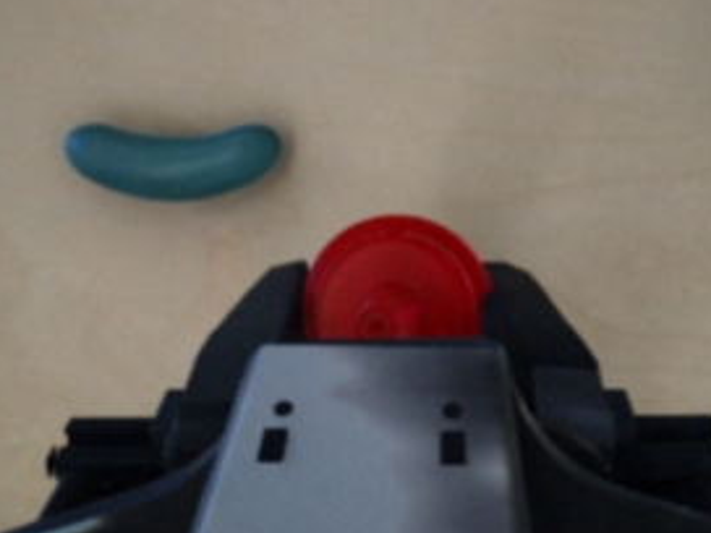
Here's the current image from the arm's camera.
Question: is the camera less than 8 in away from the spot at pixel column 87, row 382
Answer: no

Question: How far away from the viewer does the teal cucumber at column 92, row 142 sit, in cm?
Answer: 27.2 cm

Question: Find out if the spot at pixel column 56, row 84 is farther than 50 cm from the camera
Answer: no

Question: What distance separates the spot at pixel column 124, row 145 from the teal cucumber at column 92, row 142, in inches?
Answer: 0.4 in

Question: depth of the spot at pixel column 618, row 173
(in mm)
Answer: 279 mm

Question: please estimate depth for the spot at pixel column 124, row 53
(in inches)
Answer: 11.5 in

